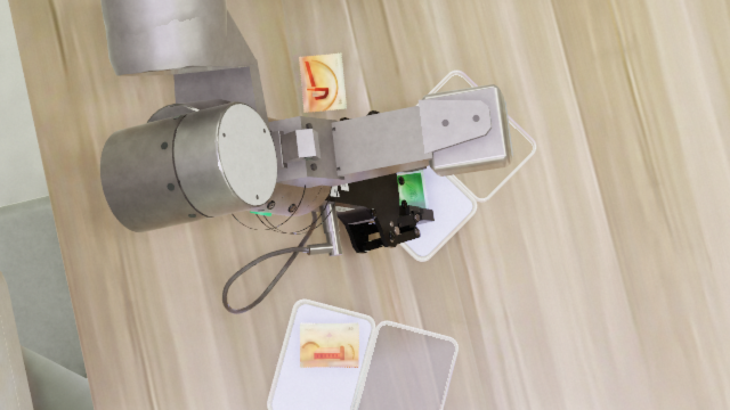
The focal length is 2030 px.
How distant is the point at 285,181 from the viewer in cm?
118.0

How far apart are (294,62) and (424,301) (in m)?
0.191

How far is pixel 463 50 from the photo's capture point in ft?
4.650

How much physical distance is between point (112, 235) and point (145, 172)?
28.9cm

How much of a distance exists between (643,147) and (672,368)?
0.504 feet

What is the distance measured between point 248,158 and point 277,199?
0.261ft

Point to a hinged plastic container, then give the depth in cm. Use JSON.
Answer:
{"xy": [400, 367], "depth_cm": 138.0}

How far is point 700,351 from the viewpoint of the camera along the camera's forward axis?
54.29 inches

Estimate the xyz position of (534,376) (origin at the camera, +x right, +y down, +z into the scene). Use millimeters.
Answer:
(115, 116, 1379)

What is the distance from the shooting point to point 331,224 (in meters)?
1.257

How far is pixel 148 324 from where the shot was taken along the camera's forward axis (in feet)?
4.565

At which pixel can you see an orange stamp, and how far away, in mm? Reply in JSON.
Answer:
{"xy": [319, 87], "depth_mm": 1415}

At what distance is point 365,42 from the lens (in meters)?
1.420

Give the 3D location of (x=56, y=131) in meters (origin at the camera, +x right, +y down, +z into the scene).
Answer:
(-0.215, -0.051, 1.415)

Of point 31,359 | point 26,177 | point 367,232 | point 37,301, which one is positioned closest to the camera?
point 367,232

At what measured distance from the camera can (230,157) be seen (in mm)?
1107

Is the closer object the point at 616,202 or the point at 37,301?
the point at 616,202

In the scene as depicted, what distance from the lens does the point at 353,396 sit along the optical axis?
1373mm

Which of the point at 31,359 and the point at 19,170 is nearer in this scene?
the point at 31,359
